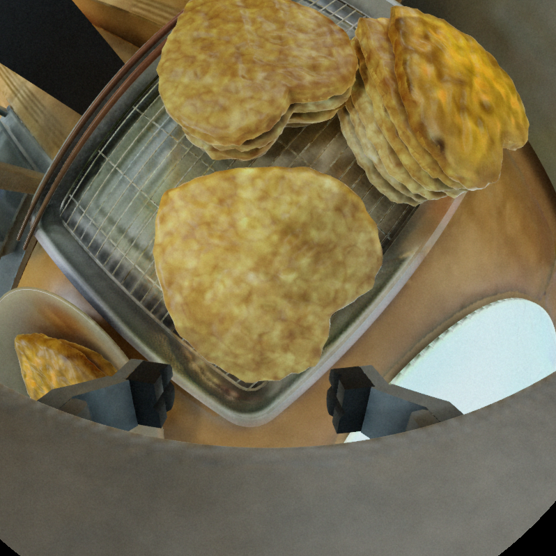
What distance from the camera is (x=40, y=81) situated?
0.726ft

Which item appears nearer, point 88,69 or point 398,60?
point 398,60

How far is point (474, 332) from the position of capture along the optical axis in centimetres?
21.9

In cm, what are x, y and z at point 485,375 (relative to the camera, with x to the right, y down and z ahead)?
(22.5, 11.3, 22.1)

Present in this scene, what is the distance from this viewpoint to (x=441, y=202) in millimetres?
187

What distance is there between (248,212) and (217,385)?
153mm

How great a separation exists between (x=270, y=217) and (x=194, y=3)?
0.167m

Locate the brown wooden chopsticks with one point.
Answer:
(106, 93)

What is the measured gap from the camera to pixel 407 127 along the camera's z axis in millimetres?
121

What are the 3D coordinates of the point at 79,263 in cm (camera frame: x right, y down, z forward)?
(-17.3, -0.8, 19.0)

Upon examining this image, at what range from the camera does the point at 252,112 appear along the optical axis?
0.408 ft

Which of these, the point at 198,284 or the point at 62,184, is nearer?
the point at 198,284

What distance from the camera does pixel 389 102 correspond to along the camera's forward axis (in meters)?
0.122

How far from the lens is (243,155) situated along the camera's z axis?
159 mm

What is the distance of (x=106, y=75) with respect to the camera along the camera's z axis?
33.8cm

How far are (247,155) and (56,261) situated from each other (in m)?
0.185

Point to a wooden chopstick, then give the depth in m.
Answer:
[85,138], 0.153 m

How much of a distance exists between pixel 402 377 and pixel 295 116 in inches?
9.49

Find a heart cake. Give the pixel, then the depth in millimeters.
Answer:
[453,124], 107 millimeters

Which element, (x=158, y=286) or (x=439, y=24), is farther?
(x=158, y=286)
